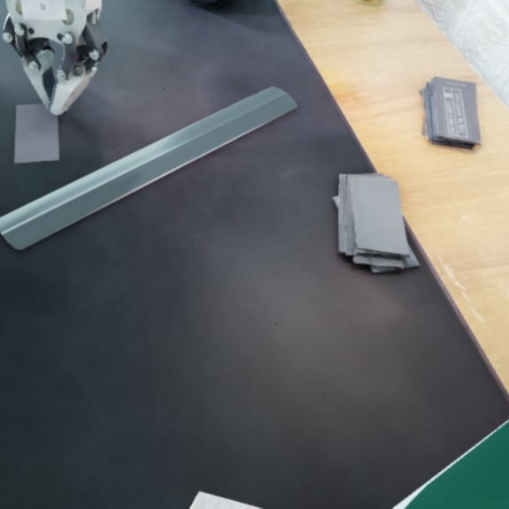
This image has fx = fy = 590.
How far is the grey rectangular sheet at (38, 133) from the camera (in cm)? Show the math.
True size: about 3.9 cm
Edge pixels: (15, 133), (58, 133)
Size in pixels = 58 - 15 = 43 px
Distance from the camera = focal length * true size / size in pixels = 590 * 3.9 / 43 = 53.5 cm
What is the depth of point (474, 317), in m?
0.45
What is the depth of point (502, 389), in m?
0.41
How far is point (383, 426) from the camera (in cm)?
39.0
